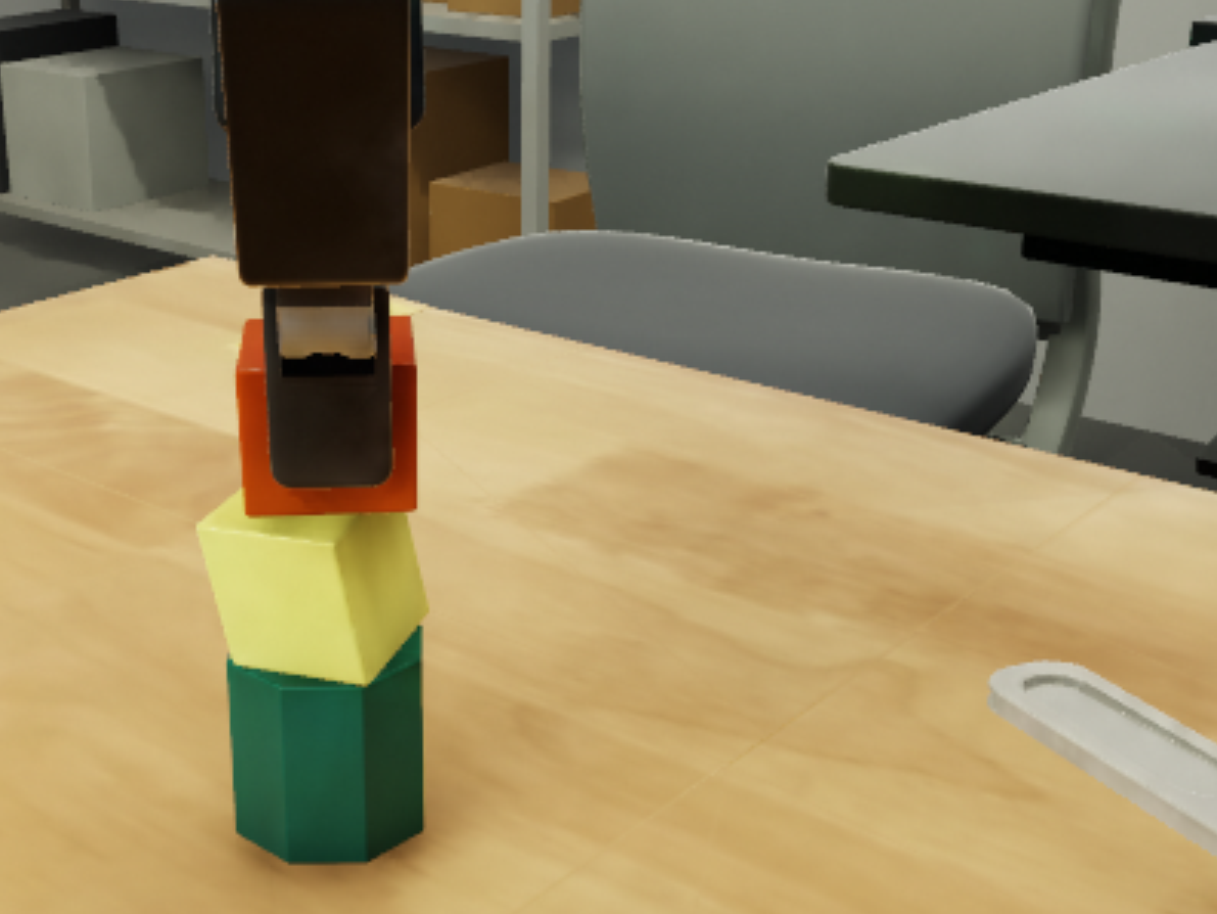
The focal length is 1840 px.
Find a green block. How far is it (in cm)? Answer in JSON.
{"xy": [332, 805], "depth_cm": 34.8}
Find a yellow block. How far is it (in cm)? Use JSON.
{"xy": [274, 621], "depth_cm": 34.1}
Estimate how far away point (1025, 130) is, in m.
0.770
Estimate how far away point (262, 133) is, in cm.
27.1
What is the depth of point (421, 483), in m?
0.541
